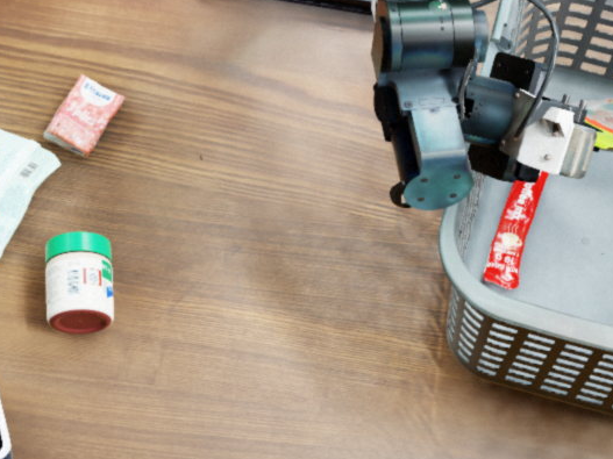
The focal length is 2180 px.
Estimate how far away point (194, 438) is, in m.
2.12
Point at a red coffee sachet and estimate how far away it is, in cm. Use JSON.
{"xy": [528, 194], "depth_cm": 219.2}
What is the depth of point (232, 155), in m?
2.24
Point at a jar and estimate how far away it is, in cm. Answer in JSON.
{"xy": [80, 289], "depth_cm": 210.4}
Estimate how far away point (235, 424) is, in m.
2.13
